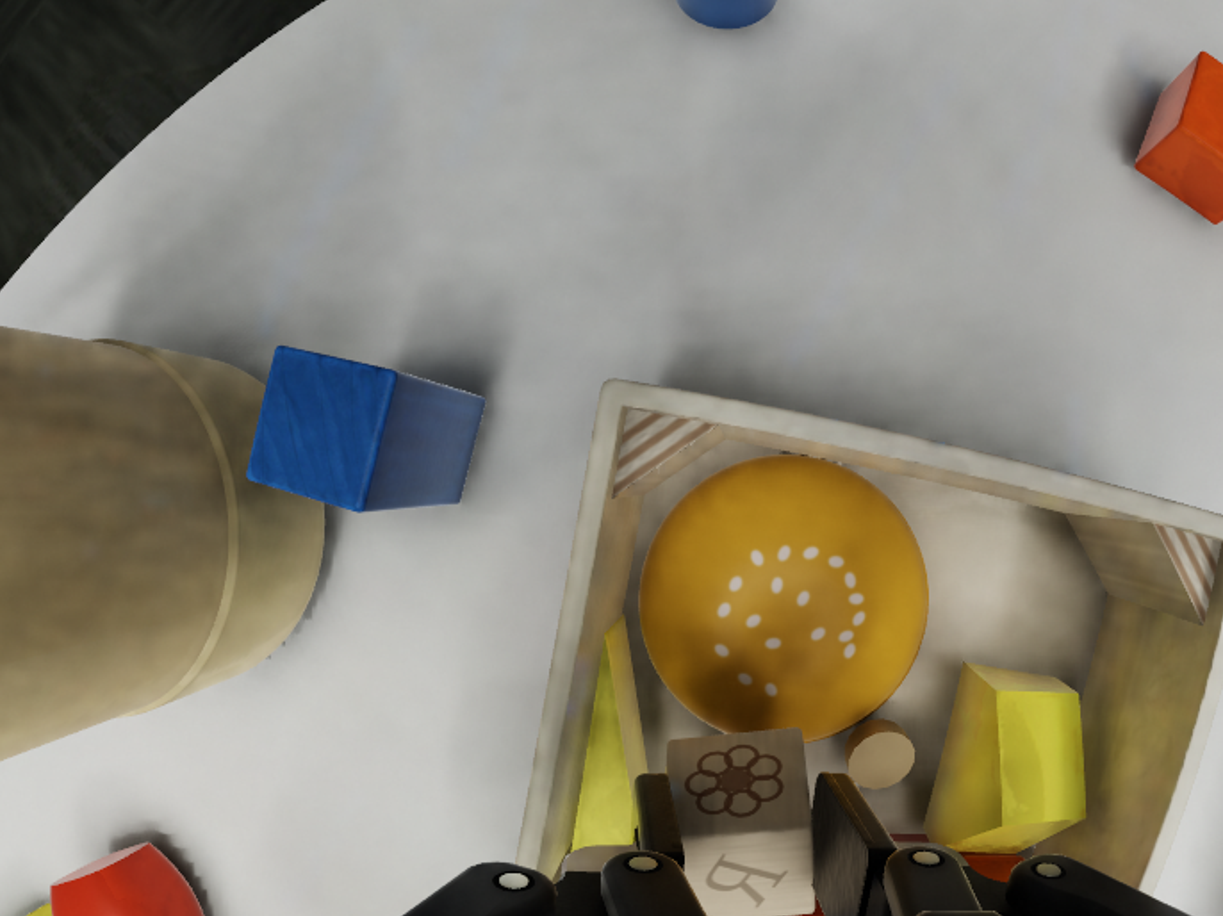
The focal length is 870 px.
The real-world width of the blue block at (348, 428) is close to 0.029 meters.
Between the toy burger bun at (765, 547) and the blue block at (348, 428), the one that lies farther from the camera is the toy burger bun.
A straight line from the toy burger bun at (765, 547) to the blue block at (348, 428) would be 0.094 meters long.
